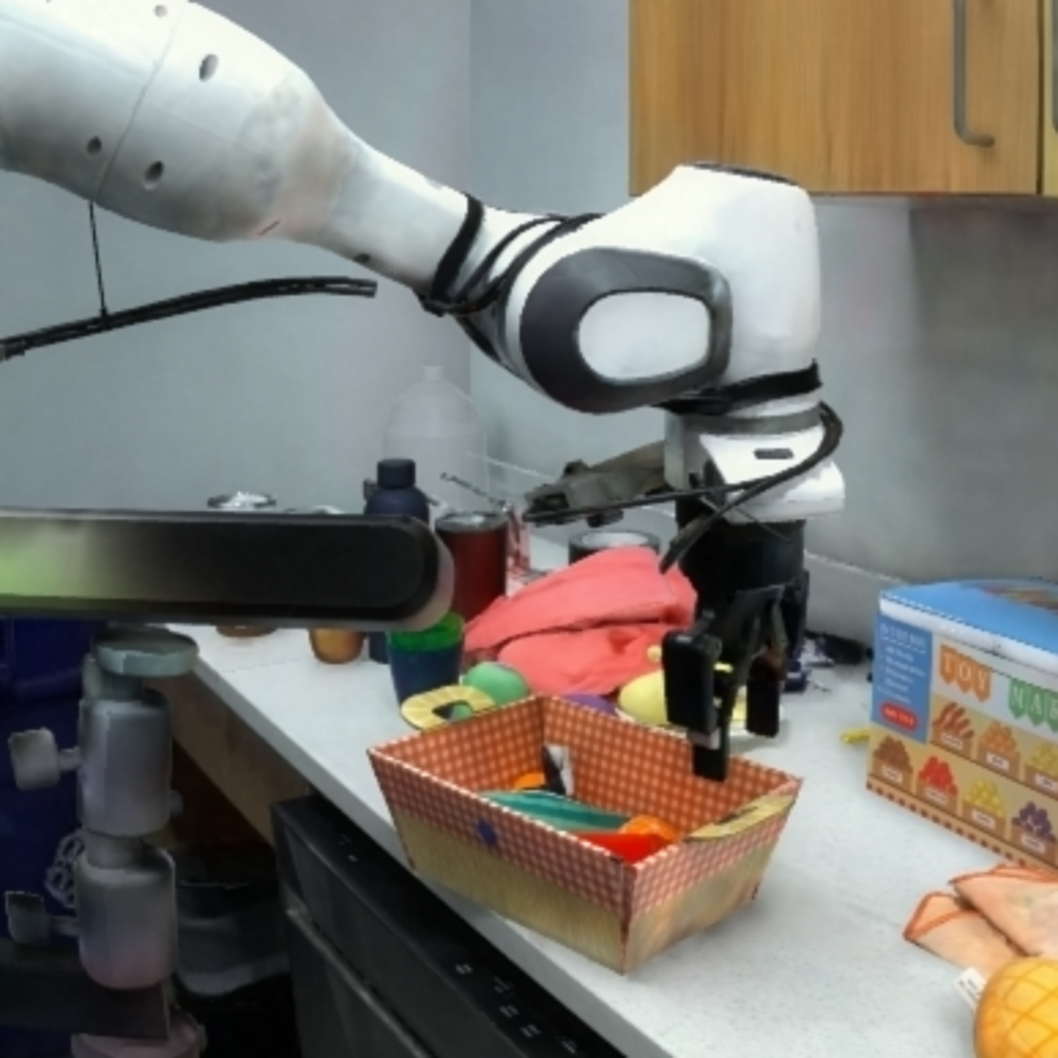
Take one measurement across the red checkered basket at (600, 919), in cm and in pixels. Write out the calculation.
Real size ≈ 28.8 cm
Edge pixels: (372, 764), (756, 891)
Size in the image = √((756 − 372)² + (891 − 764)²) = 404 px
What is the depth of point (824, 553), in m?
1.572
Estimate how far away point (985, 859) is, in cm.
101.0
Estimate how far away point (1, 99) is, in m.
0.563
